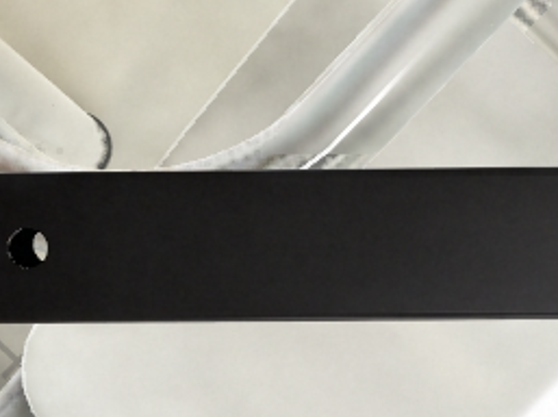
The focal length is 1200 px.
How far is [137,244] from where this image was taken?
19.6 cm

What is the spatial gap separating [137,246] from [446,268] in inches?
1.99

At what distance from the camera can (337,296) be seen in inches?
7.76

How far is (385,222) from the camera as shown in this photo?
0.648 feet

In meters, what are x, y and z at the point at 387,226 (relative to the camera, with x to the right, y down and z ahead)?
(0.018, 0.003, 0.197)

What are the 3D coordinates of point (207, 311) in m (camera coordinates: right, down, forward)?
(-0.012, 0.017, 0.196)

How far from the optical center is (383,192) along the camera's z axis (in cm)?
19.8

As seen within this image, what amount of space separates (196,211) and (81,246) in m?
0.02

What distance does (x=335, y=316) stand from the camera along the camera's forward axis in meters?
0.20

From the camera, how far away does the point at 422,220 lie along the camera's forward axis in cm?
19.8

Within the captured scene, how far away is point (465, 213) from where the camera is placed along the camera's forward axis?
7.79 inches

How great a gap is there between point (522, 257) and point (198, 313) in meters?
0.05

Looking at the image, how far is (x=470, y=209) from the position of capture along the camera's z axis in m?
0.20

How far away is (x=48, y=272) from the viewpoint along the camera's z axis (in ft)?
0.64

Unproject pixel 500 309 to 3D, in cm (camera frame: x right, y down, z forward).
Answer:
(3.6, 1.6, 19.8)

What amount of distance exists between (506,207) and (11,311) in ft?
0.27
